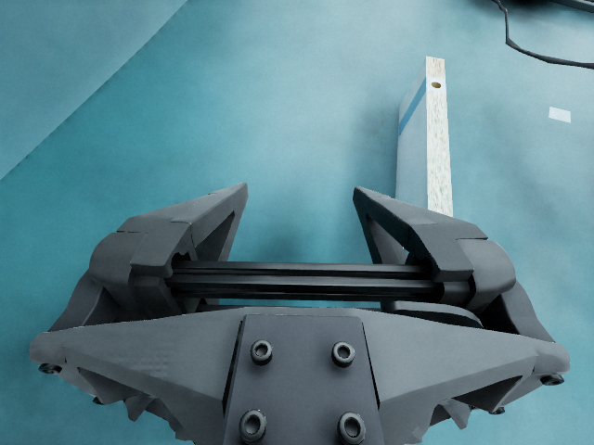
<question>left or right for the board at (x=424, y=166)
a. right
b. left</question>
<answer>a</answer>
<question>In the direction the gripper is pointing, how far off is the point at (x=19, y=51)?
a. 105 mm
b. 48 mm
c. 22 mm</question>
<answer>a</answer>
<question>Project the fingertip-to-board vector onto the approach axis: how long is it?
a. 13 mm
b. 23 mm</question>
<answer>b</answer>
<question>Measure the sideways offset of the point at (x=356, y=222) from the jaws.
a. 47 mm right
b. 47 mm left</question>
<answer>a</answer>
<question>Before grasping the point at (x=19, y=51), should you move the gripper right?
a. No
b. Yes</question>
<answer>a</answer>
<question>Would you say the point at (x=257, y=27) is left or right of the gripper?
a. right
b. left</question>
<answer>b</answer>
